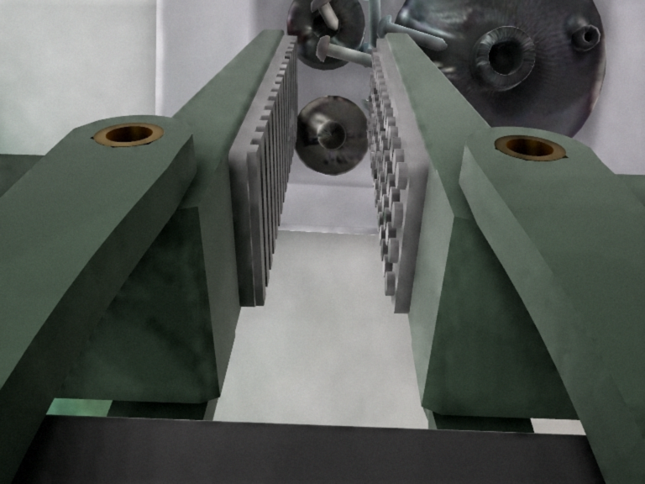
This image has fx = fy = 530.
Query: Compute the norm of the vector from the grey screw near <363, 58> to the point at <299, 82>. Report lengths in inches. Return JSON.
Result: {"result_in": 0.7}
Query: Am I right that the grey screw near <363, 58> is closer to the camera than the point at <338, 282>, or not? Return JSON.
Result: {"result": true}
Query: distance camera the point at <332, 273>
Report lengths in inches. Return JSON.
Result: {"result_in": 5.5}
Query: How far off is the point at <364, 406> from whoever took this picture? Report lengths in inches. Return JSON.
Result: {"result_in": 5.7}
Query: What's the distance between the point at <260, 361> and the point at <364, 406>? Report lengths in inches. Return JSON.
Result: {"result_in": 1.2}
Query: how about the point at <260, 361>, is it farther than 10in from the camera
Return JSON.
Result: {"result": false}
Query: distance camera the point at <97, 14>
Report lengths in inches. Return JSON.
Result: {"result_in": 5.1}
